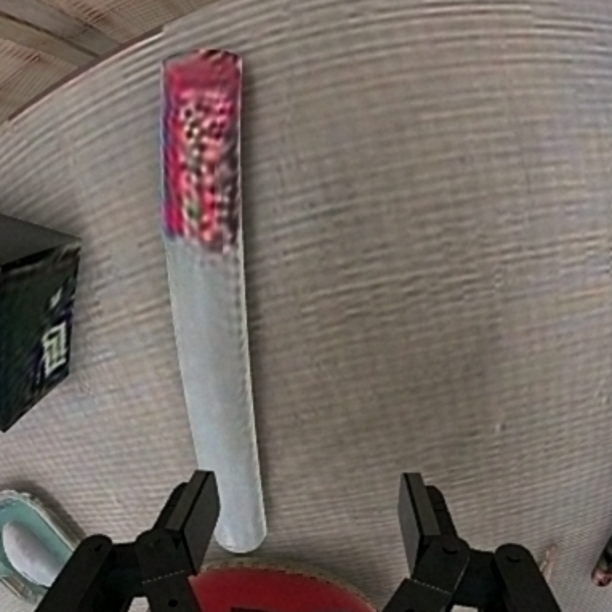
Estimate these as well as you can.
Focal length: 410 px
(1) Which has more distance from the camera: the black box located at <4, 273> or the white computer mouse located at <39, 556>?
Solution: Looks like the white computer mouse.
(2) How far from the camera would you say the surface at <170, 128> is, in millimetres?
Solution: 173 millimetres from the camera.
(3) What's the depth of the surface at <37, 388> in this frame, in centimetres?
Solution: Somewhere near 21.9 centimetres.
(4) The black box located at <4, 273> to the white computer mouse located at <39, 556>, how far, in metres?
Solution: That's roughly 0.342 metres.
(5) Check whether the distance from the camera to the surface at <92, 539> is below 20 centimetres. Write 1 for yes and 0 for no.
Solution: 1
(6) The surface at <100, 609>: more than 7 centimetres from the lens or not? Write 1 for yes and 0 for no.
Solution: 1
